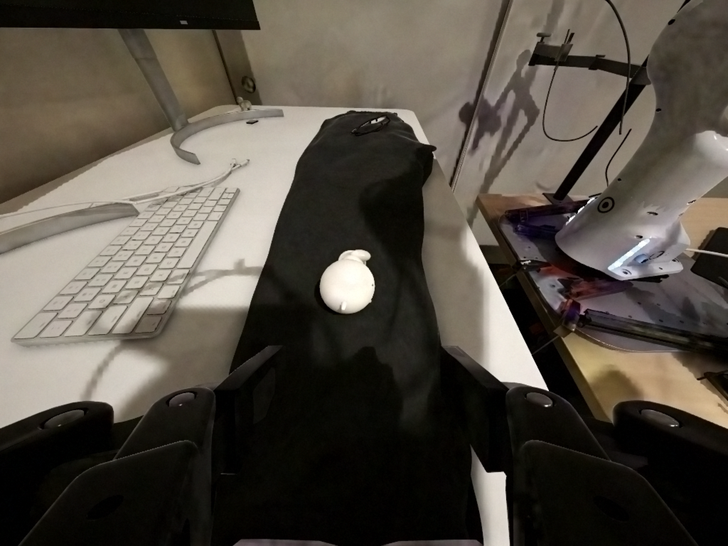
<question>Of the white keyboard at x=175, y=239 and the small white round figurine at x=338, y=285, is the latter farther from the camera?</question>
<answer>no</answer>
<question>how far past the spot at pixel x=339, y=293 is the spot at pixel x=146, y=340, depth-wise
In meters, please. Digits only.</question>
<answer>0.029</answer>
<question>Tell me the distance from the viewpoint to the spot at pixel x=493, y=207. In meters, please. Digits only.</question>
<answer>0.726</answer>
<question>The spot at pixel x=333, y=234 nearer to the lens than the spot at pixel x=274, y=188?</question>
<answer>yes</answer>
<question>From the camera, how far is the spot at pixel x=709, y=199 (meters)? Digits only.</question>
<answer>0.756</answer>
<question>distance from the spot at pixel x=415, y=361 to the small white round figurine at x=338, y=285 (meters)? Digits only.</question>
<answer>0.083</answer>
<question>Say how far the spot at pixel x=493, y=207 is from the white keyboard at x=175, y=239. In meters, please. Digits only.</question>
<answer>0.821</answer>
<question>What's the 3D distance the spot at pixel x=274, y=188 to the spot at pixel x=339, y=293 (meters)? Digits only.</question>
<answer>0.314</answer>
